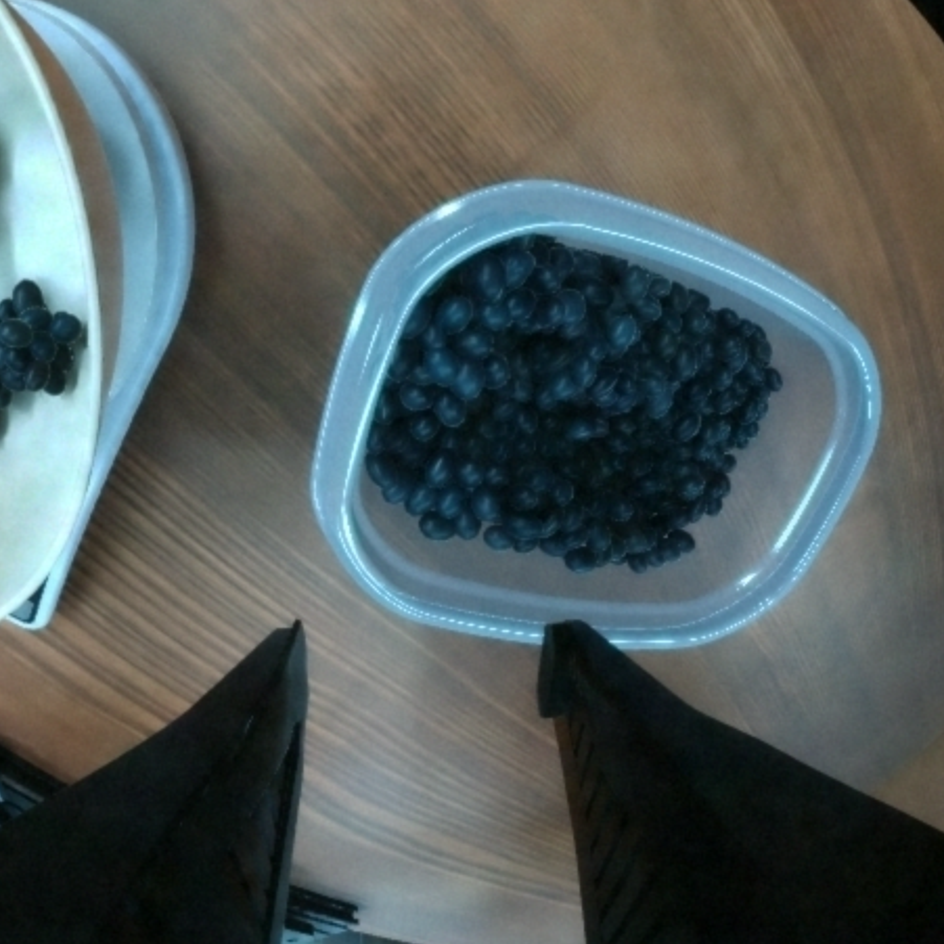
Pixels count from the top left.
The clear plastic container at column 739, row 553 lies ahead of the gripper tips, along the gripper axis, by 3.5 inches.
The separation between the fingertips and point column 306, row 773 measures 10.4 inches.
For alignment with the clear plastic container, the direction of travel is right.
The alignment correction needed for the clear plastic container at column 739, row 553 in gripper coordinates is 4.4 inches right and 1.8 inches down.
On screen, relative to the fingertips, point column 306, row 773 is lower.
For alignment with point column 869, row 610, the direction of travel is right.
